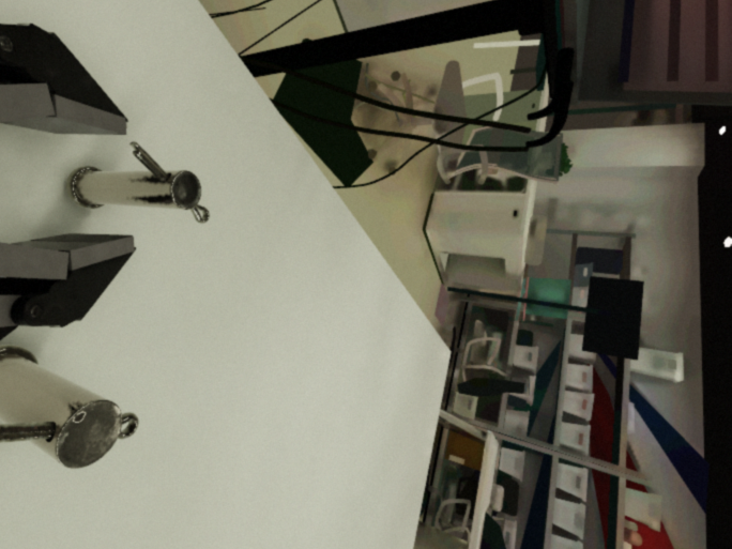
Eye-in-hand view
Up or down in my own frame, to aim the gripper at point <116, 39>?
You'd move up.
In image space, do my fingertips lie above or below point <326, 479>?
In the image, the fingertips are above point <326, 479>.
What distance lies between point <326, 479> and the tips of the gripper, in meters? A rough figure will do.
Looks like 0.38 m.
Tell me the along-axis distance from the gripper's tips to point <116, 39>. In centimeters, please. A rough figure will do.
That'd be 4 cm.
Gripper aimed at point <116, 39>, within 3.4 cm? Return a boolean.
false
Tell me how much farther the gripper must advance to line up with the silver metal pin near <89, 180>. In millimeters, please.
Close to 8 mm.
